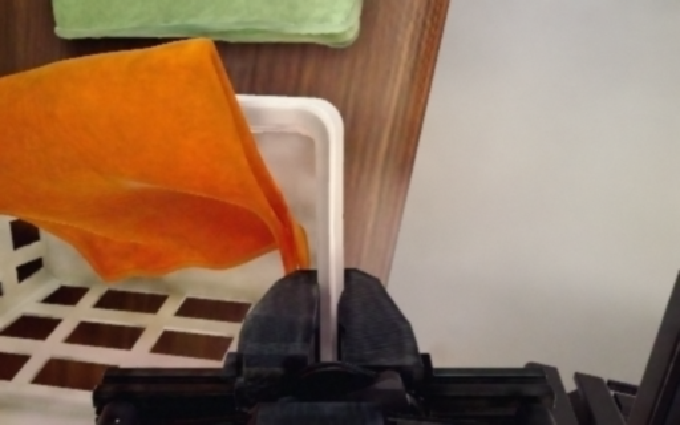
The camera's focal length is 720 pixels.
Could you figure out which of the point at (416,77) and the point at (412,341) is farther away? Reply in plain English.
My answer is the point at (416,77).
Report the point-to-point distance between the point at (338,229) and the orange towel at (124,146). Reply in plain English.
Around 5.3 cm.
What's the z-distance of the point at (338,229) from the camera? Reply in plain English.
The depth is 17.5 cm.
